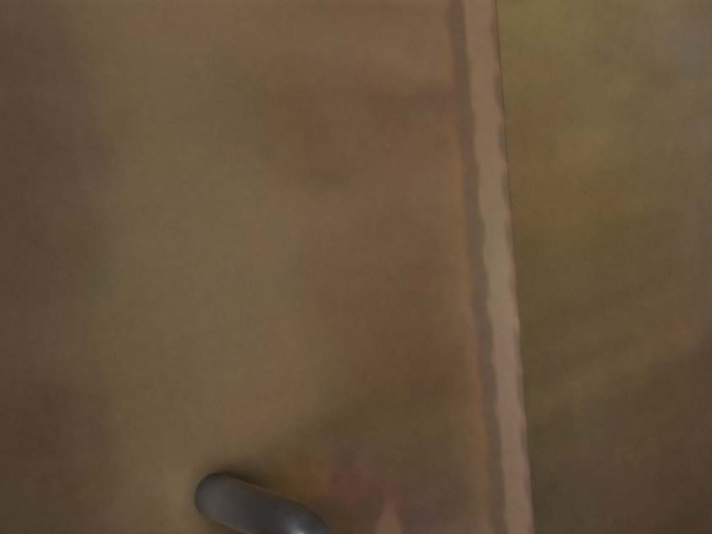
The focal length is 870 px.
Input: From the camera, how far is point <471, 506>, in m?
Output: Somewhere near 0.209 meters.
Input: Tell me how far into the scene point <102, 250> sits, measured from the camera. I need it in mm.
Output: I'd estimate 143 millimeters.
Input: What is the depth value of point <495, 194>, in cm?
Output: 21.2 centimeters or so.
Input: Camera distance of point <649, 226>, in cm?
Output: Estimated at 43.0 centimeters.
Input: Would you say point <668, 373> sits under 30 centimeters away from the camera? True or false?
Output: False.
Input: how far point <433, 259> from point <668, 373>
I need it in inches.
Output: My estimate is 11.5 inches.
